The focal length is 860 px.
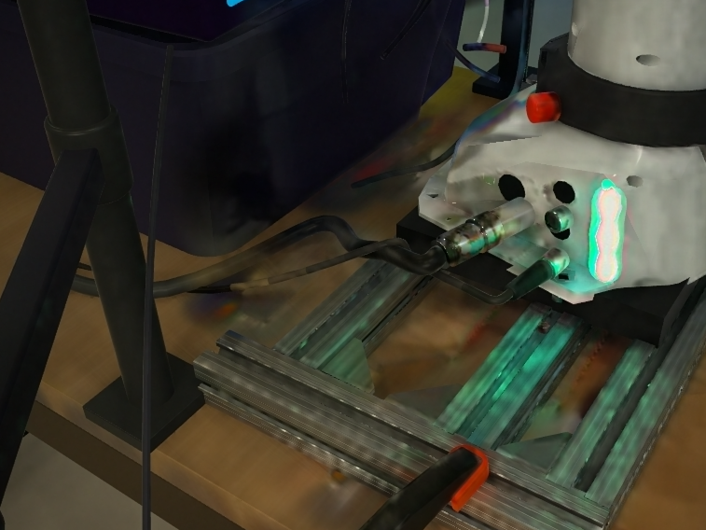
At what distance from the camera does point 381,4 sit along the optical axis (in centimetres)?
71.8

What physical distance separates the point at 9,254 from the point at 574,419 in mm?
484

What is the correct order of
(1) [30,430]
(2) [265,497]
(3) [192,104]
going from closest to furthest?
(2) [265,497] → (3) [192,104] → (1) [30,430]

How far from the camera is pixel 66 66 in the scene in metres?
0.425

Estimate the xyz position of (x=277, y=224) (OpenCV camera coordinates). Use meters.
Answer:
(-0.067, -0.036, 0.758)

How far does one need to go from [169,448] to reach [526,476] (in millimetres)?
229

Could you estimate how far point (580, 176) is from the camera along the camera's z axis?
21.61 inches

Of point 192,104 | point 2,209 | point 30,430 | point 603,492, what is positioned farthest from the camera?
point 2,209

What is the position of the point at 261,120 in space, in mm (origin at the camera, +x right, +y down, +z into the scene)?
(-70, -110, 655)

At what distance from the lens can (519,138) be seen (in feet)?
1.905

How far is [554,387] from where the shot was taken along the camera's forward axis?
1.904 ft

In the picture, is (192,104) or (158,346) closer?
(158,346)

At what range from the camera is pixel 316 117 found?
2.376ft

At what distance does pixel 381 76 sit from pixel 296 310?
0.248 meters

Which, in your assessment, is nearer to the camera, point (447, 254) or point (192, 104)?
point (447, 254)

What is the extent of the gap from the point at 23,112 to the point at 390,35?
32.3 centimetres

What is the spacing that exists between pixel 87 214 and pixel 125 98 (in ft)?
0.767

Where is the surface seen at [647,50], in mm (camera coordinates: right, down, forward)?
(169, -123, 494)

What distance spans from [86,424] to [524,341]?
1.014 feet

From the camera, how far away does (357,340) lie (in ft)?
1.919

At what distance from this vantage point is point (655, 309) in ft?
1.819

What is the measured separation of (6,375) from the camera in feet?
1.044

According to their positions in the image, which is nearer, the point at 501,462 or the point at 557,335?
the point at 501,462
